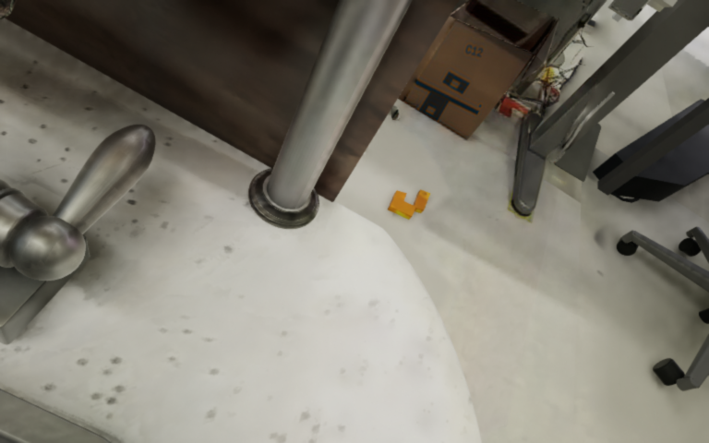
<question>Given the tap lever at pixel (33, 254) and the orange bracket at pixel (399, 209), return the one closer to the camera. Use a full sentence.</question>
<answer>Out of the tap lever at pixel (33, 254) and the orange bracket at pixel (399, 209), closest to the camera is the tap lever.</answer>
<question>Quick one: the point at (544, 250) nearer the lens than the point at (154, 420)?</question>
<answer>No</answer>
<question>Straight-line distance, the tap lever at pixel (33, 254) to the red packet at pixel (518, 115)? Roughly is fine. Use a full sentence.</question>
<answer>The direct distance between the tap lever at pixel (33, 254) and the red packet at pixel (518, 115) works out to 5 ft.</answer>
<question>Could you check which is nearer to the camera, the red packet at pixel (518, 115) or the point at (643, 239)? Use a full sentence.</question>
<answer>Checking the red packet at pixel (518, 115) against the point at (643, 239), the one with less depth is the point at (643, 239).</answer>
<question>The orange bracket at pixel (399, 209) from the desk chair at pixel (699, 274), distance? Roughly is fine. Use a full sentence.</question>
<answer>The 3D distance between the orange bracket at pixel (399, 209) and the desk chair at pixel (699, 274) comes to 3 ft.</answer>
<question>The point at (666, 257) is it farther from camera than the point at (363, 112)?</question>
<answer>Yes</answer>
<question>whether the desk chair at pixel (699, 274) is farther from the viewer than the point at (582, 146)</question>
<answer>No</answer>
